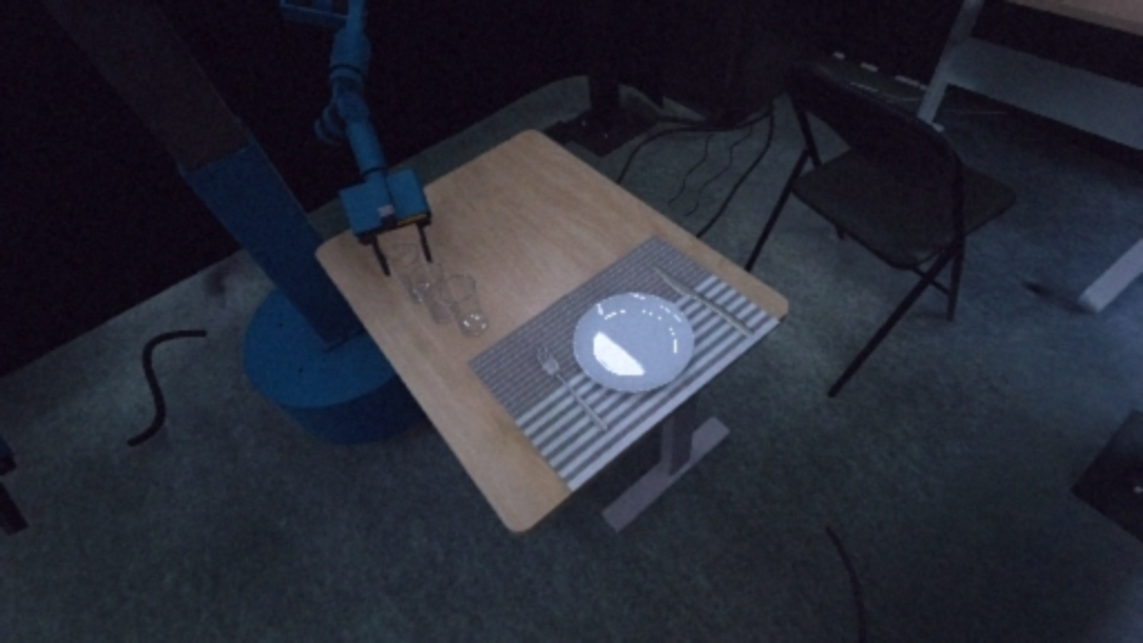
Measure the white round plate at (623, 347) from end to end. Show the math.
Physical span ≈ 20.2 cm
Opposite edges: (574, 342), (694, 342)
Span in the image = 694 - 574 = 120 px
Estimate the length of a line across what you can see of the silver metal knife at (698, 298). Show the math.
Physical span ≈ 21.6 cm
Opposite edges: (656, 271), (754, 334)
Span in the image = √((754 - 656)² + (334 - 271)²) = 117 px
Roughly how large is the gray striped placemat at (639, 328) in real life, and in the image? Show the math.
Physical span ≈ 44.7 cm
Opposite edges: (520, 426), (709, 272)
Span in the image = √((709 - 520)² + (426 - 272)²) = 244 px
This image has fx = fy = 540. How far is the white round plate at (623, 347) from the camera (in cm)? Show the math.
Distance from the camera = focal length · physical span / span in the image = 540 · 20.2 / 120 = 90.9 cm
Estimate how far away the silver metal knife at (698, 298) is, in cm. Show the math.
Distance from the camera = focal length · physical span / span in the image = 540 · 21.6 / 117 = 99.7 cm
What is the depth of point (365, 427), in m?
1.44
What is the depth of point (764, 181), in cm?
201.7
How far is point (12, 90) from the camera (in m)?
1.25
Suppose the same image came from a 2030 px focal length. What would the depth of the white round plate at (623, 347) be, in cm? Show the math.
Distance from the camera = focal length · physical span / span in the image = 2030 · 20.2 / 120 = 341.7 cm
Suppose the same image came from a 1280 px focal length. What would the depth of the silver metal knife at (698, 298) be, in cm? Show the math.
Distance from the camera = focal length · physical span / span in the image = 1280 · 21.6 / 117 = 236.3 cm
